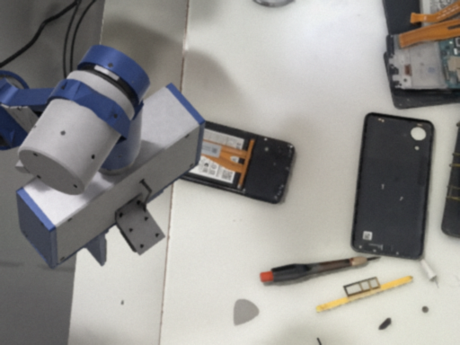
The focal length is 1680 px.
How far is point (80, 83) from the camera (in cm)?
115.6
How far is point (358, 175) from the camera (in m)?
1.816
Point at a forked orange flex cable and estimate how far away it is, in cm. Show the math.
Location: (442, 30)
Opposite edges: (396, 41), (449, 29)
Size in pixels = sqrt((449 - 396)**2 + (41 - 29)**2) = 54 px
True size ~ 6.2 cm
Distance = focal length * true size / size in pixels = 1680 * 6.2 / 54 = 192.9 cm
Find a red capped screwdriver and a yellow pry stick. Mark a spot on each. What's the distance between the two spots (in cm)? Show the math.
Red capped screwdriver: pixel (277, 276), depth ~ 175.3 cm
Yellow pry stick: pixel (319, 309), depth ~ 175.5 cm
Offset in the image plane ~ 5.6 cm
Depth offset = 175.5 - 175.3 = 0.2 cm
Total distance = sqrt(offset in the image plane**2 + depth offset**2) = sqrt(5.6**2 + 0.2**2) = 5.6 cm
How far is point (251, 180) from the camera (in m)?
1.803
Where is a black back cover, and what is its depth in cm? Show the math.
Location: (388, 147)
Opposite edges: (356, 182), (429, 189)
Size in pixels = sqrt((429 - 356)**2 + (189 - 182)**2) = 73 px
True size ~ 7.9 cm
Distance = focal length * true size / size in pixels = 1680 * 7.9 / 73 = 181.8 cm
